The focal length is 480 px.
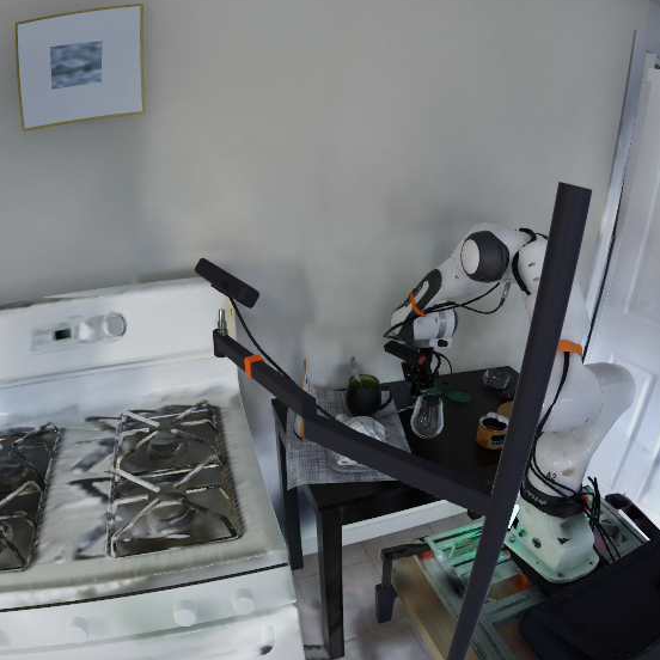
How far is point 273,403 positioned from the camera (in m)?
1.454

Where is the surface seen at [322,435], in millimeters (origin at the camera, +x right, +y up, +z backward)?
(-11, -126, -573)

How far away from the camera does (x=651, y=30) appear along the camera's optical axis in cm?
133.5

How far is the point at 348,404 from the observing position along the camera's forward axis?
1355mm

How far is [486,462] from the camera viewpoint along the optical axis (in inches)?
46.69

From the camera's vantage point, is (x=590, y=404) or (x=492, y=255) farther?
(x=492, y=255)

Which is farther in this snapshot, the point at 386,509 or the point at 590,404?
the point at 386,509

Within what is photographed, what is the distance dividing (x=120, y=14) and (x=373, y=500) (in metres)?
1.342

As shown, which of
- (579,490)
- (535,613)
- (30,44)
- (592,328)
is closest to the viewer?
(535,613)

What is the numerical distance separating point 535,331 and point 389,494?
32.06 inches

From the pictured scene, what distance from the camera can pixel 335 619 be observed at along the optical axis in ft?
4.094

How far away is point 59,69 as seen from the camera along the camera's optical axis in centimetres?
95.5

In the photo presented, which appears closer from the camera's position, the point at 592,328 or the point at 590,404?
the point at 590,404

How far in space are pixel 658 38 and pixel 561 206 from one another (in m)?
1.815

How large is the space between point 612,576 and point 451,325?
30.19 inches

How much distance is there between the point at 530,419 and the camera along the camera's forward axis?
40.4 centimetres

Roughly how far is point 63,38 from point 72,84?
0.403ft

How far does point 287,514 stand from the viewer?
159.4 centimetres

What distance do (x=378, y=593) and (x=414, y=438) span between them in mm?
506

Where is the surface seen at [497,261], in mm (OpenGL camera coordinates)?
(310, 134, -865)

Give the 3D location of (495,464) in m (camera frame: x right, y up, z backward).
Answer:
(0.429, -0.352, -1.178)

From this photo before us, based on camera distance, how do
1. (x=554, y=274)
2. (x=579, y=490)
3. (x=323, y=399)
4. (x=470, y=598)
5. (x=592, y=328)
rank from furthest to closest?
(x=592, y=328) > (x=323, y=399) > (x=579, y=490) > (x=470, y=598) > (x=554, y=274)

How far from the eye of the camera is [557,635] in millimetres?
618
